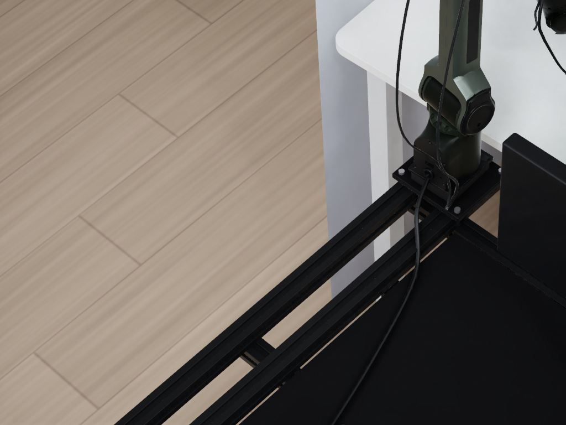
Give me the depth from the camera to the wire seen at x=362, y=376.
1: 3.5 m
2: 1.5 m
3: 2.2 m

3

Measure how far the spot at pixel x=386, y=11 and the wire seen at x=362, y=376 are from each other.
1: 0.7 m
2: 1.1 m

1

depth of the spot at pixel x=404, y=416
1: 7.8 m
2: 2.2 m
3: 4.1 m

2

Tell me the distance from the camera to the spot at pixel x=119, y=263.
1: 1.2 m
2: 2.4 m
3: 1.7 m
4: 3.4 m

4

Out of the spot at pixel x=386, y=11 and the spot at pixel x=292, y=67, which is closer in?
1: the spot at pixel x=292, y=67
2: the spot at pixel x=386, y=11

2

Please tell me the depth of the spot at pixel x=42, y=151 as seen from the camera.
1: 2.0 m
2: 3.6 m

2

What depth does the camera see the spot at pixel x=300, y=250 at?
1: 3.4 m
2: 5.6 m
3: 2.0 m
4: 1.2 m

1

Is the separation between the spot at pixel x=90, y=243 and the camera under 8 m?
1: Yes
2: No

1

